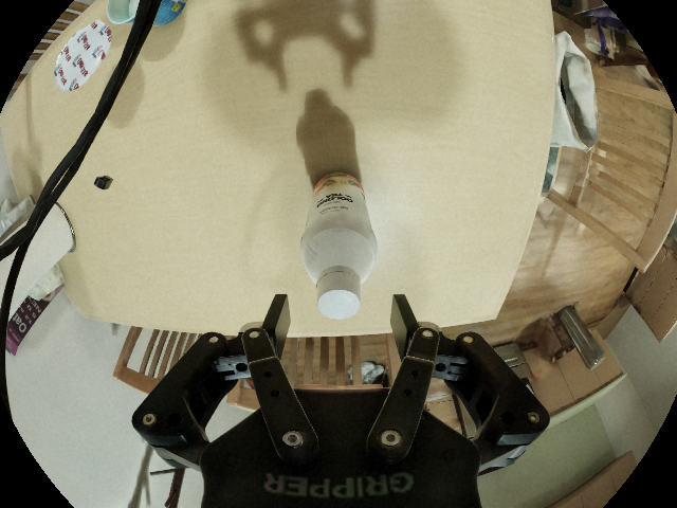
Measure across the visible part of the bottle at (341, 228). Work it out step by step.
Physical size ~ 5.7 cm
Opposite edges: (304, 228), (372, 228)
Size in the image = 372 - 304 = 68 px
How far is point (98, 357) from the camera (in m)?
0.597
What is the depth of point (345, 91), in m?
0.261
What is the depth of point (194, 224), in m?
0.363
